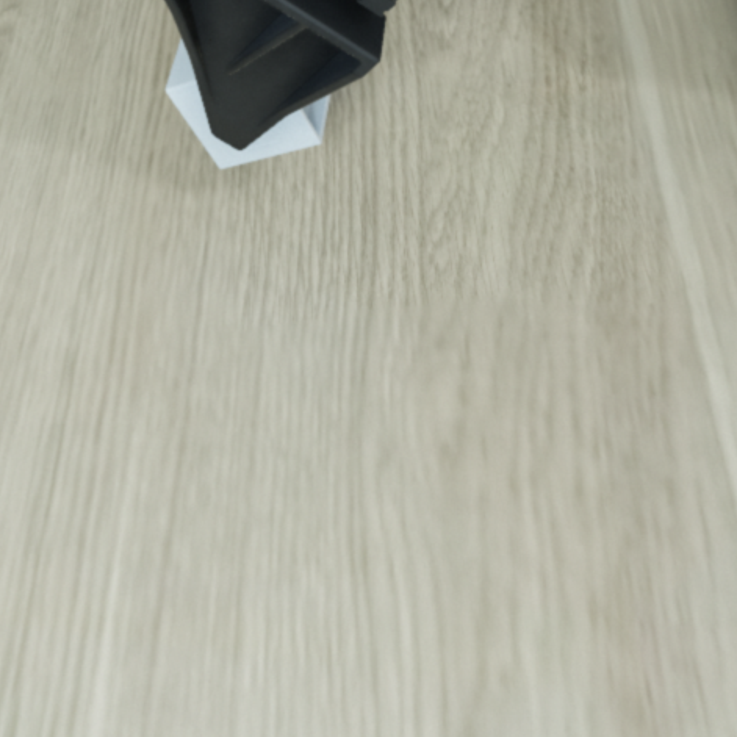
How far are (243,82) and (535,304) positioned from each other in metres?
0.120

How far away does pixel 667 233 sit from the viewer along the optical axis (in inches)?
18.14

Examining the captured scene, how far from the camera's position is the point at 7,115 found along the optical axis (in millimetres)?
497

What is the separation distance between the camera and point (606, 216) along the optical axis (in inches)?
18.33

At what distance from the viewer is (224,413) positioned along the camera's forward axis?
41.0cm

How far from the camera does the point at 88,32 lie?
530mm

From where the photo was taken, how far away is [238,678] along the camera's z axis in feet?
1.174

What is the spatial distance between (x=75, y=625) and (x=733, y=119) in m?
0.298

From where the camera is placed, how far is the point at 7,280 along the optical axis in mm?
443

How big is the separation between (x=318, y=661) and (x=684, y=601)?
0.099 meters

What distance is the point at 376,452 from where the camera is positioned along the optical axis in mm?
403

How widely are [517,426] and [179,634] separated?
0.119m

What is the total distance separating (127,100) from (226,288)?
108mm

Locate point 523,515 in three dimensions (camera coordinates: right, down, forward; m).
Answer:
(0.043, 0.041, 0.391)

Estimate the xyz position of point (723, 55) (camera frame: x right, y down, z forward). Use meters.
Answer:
(0.137, -0.122, 0.521)

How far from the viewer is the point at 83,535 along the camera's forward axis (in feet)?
1.255

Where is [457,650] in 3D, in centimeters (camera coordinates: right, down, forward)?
(2.2, 7.3, 36.5)
